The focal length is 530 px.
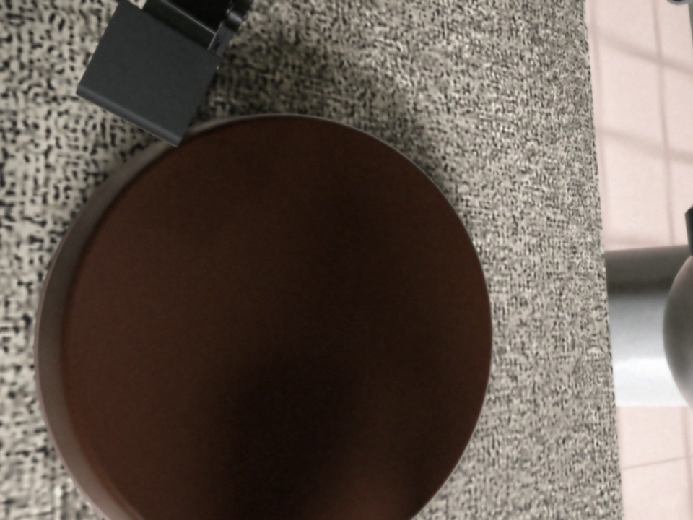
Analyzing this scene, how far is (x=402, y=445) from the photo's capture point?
0.18m

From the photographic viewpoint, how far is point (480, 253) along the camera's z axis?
0.23 meters

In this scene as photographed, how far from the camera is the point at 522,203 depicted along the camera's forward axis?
244 millimetres

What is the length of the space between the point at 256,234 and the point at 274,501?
0.260 feet

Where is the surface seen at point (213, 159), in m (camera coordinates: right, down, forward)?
(-0.040, -0.030, 0.162)

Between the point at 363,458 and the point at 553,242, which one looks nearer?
the point at 363,458

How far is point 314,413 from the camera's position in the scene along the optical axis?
166mm

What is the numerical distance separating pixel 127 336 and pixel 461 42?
0.616 feet

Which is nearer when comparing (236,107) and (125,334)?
(125,334)

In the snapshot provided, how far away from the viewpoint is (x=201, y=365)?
154mm

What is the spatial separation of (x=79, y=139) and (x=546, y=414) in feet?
0.70

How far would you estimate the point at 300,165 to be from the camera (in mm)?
174

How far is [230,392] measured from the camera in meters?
0.16

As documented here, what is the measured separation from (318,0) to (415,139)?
6.6 cm

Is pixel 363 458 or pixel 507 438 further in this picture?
pixel 507 438

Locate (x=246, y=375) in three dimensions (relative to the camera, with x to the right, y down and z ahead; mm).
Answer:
(-29, 34, 159)

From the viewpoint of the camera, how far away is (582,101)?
27.2 cm
